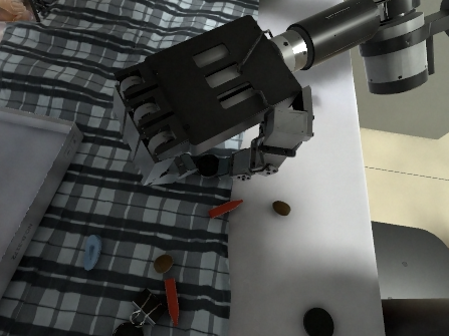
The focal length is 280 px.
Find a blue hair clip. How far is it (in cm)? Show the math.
Position in the image: (92, 260)
Edges: (89, 269), (95, 234)
Span in pixels = √((95 - 89)² + (269 - 234)²) = 36 px
Physical span ≈ 3.8 cm
Distance from the camera = focal length × physical span / span in pixels = 280 × 3.8 / 36 = 29.6 cm
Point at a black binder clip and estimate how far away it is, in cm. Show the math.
Position in the image: (148, 301)
Edges: (133, 300), (156, 322)
Span in pixels = √((156 - 133)² + (322 - 300)²) = 32 px
Physical span ≈ 3.3 cm
Distance from the camera = focal length × physical span / span in pixels = 280 × 3.3 / 32 = 28.9 cm
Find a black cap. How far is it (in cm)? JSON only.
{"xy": [206, 165], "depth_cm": 38.6}
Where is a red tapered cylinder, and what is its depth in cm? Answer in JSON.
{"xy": [170, 288], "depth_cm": 30.1}
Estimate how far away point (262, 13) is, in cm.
56.0
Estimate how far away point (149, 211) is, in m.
0.347
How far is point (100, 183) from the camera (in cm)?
36.1
